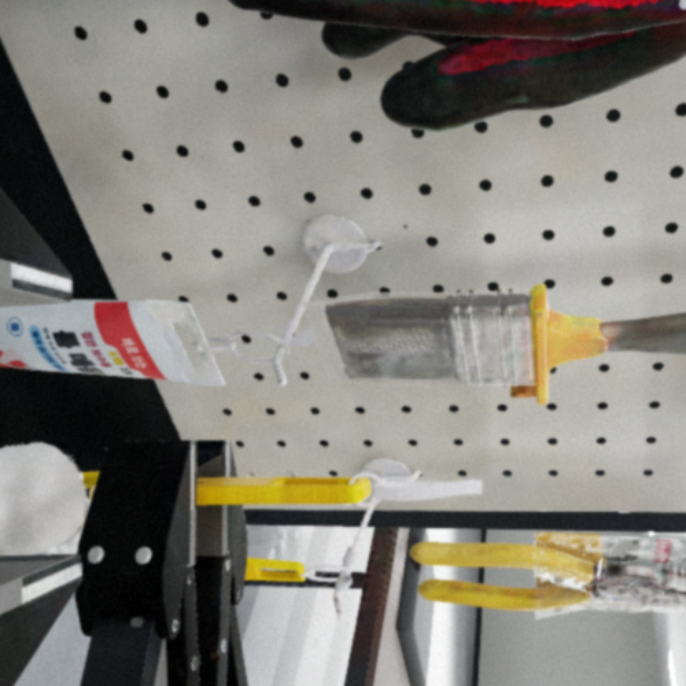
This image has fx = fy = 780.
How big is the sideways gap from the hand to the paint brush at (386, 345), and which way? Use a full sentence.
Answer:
The TCP must translate sideways to align with the paint brush at (386, 345), by 5.7 centimeters to the right.
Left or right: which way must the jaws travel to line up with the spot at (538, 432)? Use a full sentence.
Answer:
Aligning the TCP with the spot at (538, 432) requires a shift to the right.
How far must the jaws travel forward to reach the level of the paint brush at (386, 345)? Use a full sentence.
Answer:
The axial distance from the jaws to the paint brush at (386, 345) is 17.5 centimeters.
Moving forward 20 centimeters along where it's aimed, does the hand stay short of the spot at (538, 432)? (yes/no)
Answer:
Yes
